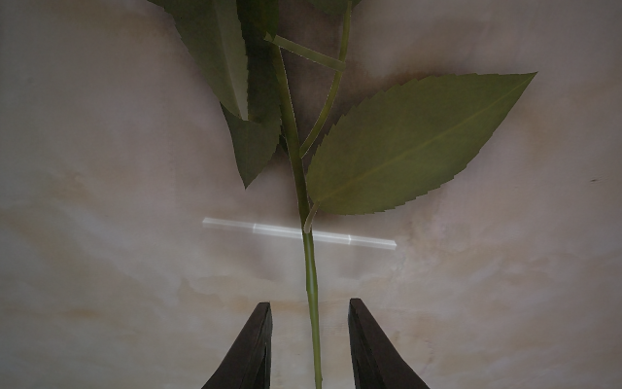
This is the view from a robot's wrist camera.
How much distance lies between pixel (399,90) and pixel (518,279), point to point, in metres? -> About 0.112 m, straight-line.
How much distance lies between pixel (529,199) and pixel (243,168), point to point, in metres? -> About 0.107 m, straight-line.
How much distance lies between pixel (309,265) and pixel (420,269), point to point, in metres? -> About 0.050 m, straight-line.
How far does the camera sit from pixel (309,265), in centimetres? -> The camera is 10.0 cm from pixel (309,265).
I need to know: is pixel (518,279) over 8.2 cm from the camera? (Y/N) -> Y
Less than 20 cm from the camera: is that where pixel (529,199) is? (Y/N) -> Y
